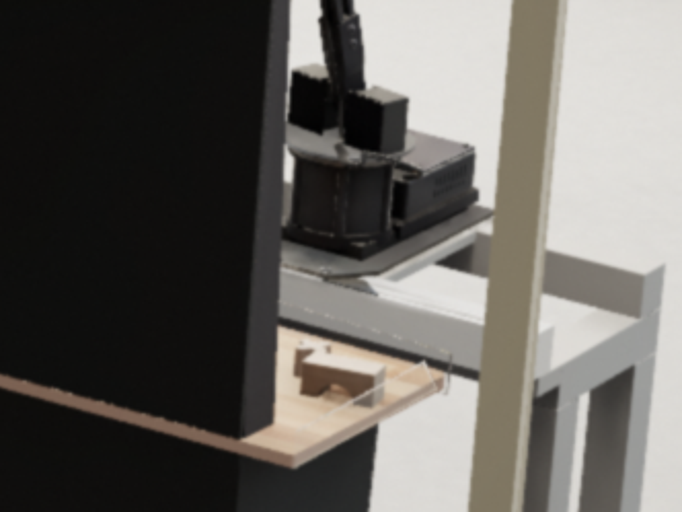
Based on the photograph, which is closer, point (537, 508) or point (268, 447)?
point (268, 447)

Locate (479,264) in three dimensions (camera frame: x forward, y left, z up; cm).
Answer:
(470.4, -11.8, -0.7)

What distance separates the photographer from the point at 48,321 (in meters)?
4.293

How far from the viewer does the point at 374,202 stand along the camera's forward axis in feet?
15.050

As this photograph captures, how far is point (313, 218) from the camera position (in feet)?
15.053

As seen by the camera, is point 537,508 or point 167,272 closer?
point 167,272

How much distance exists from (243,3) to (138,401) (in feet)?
1.120

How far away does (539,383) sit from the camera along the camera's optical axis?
4493mm

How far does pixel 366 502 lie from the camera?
4.431 metres

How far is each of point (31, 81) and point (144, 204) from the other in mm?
131

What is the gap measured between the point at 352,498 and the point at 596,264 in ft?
1.197

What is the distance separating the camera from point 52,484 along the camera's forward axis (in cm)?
433.7

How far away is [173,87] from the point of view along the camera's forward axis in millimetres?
4180

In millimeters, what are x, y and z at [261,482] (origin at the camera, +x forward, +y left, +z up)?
(4274, 61, -174)

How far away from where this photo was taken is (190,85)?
13.690ft

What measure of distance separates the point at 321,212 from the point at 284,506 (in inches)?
13.98
